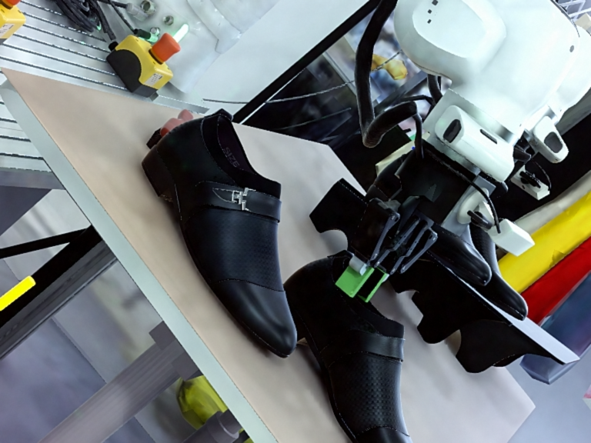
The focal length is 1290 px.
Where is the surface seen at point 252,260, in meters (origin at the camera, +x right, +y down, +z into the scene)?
(-0.043, 0.038, 1.278)

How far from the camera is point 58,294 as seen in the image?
2418 mm

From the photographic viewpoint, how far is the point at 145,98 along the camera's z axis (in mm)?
2120

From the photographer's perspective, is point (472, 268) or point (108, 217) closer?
point (108, 217)

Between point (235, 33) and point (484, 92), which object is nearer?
point (484, 92)

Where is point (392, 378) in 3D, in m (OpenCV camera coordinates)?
(0.098, 0.159, 1.309)

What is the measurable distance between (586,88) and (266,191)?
831 mm

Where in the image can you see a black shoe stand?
(456, 296)

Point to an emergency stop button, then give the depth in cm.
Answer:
(146, 78), 205.6 cm

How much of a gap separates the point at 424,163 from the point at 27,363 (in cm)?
177.3

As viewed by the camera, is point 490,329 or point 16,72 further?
point 490,329

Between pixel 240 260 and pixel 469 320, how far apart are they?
2.193ft

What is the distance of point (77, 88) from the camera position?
1371mm

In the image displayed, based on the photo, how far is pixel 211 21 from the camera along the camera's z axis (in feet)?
7.134

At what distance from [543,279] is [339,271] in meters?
1.981

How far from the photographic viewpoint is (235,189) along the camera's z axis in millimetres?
1291

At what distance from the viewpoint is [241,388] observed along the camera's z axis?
115.4cm

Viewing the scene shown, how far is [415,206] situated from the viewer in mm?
1291

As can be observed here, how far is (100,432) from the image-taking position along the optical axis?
129.8cm
